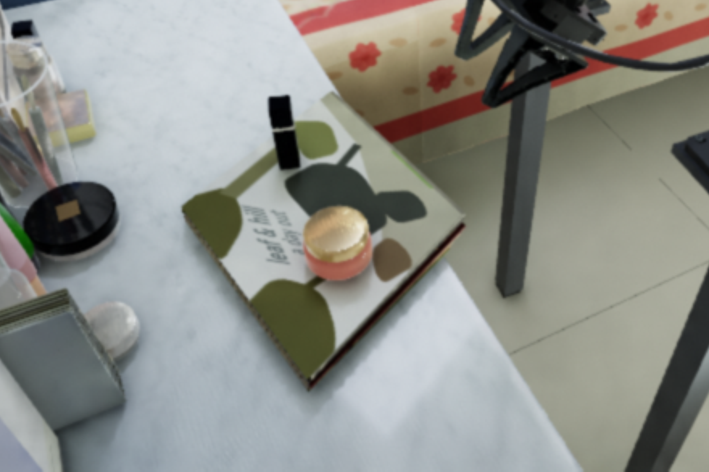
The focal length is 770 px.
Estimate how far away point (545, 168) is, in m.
1.806
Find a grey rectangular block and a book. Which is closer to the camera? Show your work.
Grey rectangular block: pixel (50, 380), depth ≈ 53.7 cm
Book: pixel (316, 314), depth ≈ 63.1 cm
Comparison: 53.7 < 63.1
Closer: grey rectangular block
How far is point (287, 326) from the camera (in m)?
0.623
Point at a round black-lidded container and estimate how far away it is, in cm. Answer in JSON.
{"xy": [89, 207], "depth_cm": 71.2}
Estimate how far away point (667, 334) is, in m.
1.488
